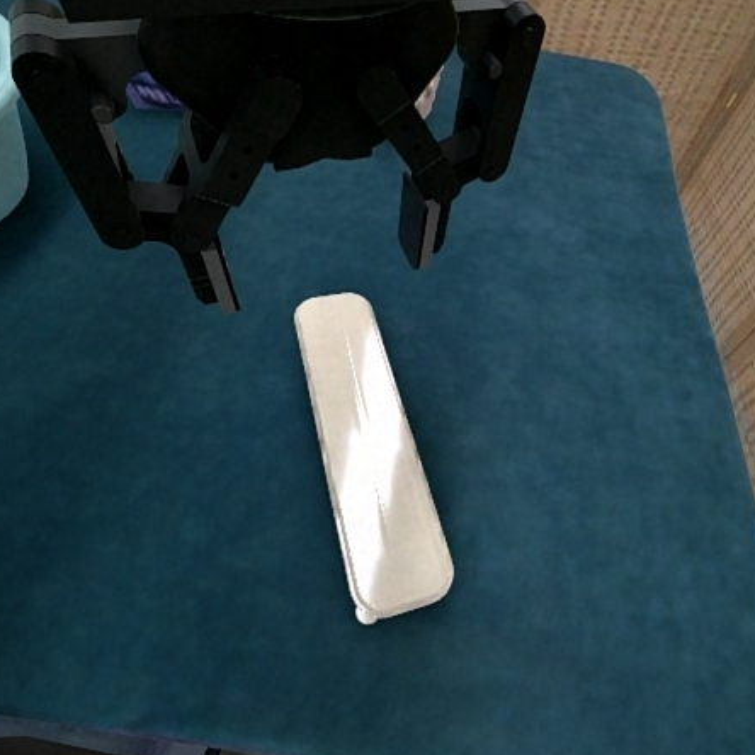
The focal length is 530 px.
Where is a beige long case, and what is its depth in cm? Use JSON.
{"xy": [340, 351], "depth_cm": 33.3}
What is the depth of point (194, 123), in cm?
16.1
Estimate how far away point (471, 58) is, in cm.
16.4
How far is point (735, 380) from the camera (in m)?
0.929
